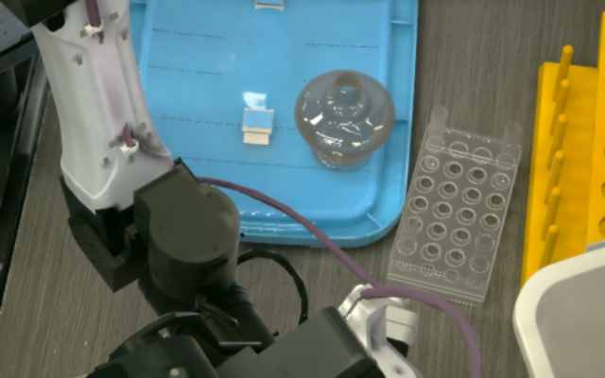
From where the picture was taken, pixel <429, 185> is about 1.6 m away.
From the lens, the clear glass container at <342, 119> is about 1.6 m away.
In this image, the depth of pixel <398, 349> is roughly 1.4 m.
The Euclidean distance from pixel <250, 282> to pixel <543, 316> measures 0.3 m.
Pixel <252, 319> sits 1.4 m from the camera.
